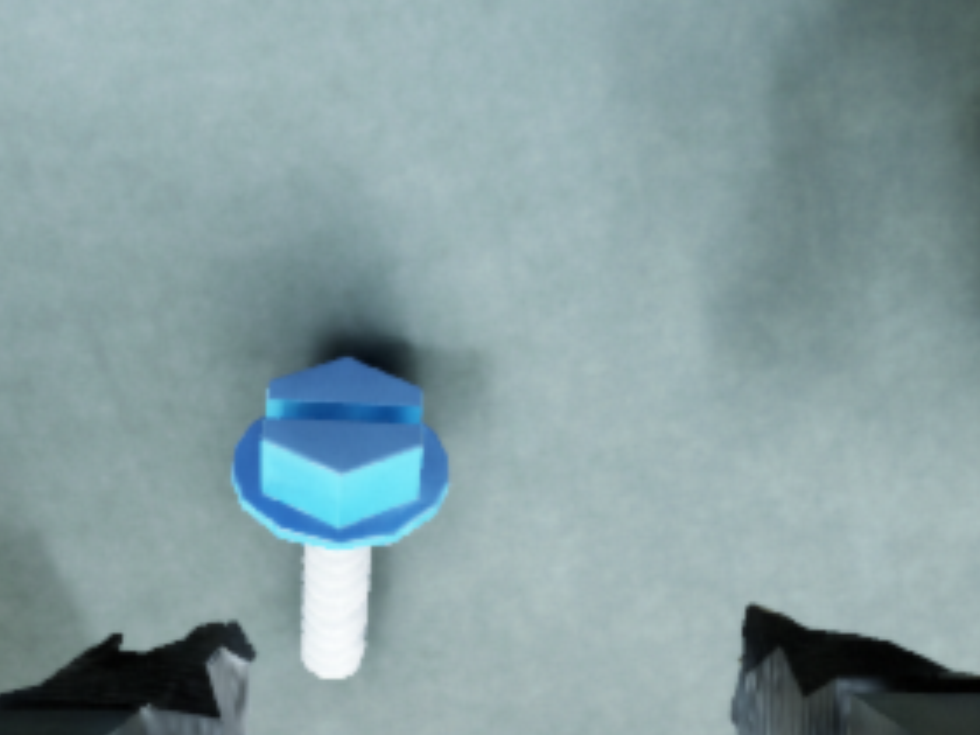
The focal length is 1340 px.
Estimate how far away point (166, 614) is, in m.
0.242
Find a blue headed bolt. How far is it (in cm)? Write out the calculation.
Position in the image: (348, 488)
Opposite edges: (234, 462), (391, 542)
Span in the image = sqrt((391 - 234)^2 + (542 - 462)^2) = 176 px
Actual span ≈ 2.8 cm
Depth = focal length * actual span / span in the image = 1340 * 2.8 / 176 = 21.3 cm
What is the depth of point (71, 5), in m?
0.197
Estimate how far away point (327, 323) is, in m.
0.219
